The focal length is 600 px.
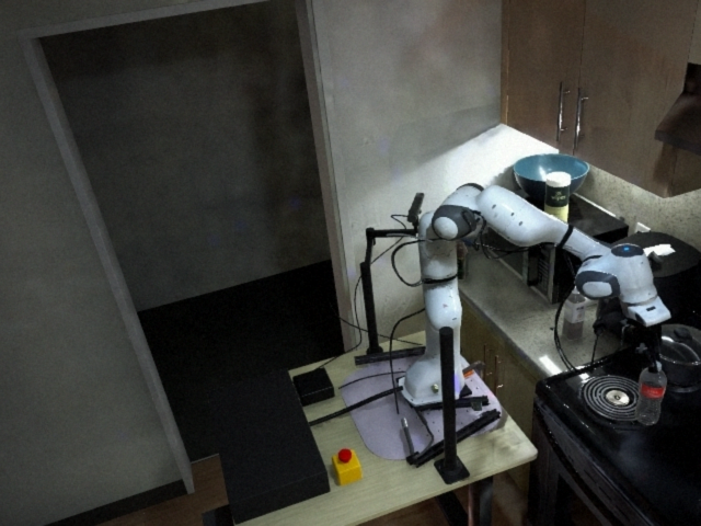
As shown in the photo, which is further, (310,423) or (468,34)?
(468,34)

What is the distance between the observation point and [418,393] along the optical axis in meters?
1.947

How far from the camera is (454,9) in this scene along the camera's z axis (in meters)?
2.160

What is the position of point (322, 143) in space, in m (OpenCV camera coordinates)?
(-0.106, -0.453, 2.274)

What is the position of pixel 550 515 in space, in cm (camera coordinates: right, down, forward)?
(67.8, 85.6, 204.0)

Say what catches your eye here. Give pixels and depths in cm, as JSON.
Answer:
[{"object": "clear bottle", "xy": [650, 407], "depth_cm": 161.9}]

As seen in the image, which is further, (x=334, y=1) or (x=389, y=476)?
(x=334, y=1)

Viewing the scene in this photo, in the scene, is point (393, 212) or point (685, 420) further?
point (393, 212)

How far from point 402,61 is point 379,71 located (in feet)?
0.307

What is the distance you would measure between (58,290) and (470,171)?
5.431 ft

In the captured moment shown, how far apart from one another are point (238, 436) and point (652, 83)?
1566 millimetres

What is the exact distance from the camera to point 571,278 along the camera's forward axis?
225.5 cm

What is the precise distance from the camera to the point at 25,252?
205.9 centimetres

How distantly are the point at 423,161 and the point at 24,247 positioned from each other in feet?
4.882

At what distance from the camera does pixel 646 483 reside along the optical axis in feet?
5.077

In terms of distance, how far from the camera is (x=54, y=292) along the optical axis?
7.071 feet

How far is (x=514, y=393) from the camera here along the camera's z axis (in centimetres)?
233.7

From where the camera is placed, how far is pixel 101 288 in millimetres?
2208
